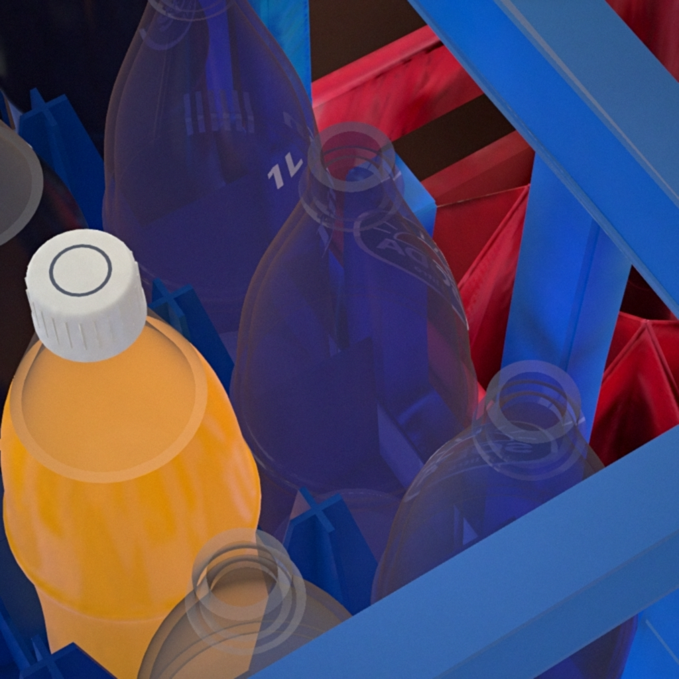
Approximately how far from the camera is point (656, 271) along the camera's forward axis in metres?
0.486

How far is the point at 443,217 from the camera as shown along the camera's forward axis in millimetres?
1070

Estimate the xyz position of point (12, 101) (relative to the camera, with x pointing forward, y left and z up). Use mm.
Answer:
(707, 126, 92)

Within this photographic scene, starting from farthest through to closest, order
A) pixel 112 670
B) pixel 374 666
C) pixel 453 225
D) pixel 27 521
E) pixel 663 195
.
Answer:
pixel 453 225 > pixel 112 670 > pixel 27 521 > pixel 663 195 > pixel 374 666

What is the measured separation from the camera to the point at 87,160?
2.276 feet

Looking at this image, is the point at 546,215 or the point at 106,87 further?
the point at 106,87

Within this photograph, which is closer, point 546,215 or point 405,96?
point 546,215

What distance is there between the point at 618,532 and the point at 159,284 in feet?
0.832

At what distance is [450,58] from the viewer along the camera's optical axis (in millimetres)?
993

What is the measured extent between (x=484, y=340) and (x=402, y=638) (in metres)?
0.663

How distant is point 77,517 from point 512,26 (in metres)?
0.196

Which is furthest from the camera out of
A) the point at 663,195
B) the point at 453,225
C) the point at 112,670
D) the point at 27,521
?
the point at 453,225

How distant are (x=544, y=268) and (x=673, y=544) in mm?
127

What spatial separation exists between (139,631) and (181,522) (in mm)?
66

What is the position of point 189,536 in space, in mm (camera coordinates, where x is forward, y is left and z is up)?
(572, 47, -61)

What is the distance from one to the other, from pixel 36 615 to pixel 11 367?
6.47 inches

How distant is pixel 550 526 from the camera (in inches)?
16.02

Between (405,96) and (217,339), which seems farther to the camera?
(405,96)

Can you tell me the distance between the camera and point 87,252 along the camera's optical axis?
502 millimetres

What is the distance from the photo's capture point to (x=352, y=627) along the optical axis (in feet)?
1.296

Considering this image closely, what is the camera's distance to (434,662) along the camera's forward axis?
391mm

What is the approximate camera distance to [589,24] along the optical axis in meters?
0.481

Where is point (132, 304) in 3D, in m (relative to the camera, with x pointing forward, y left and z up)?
(0.502, 0.057, 0.010)
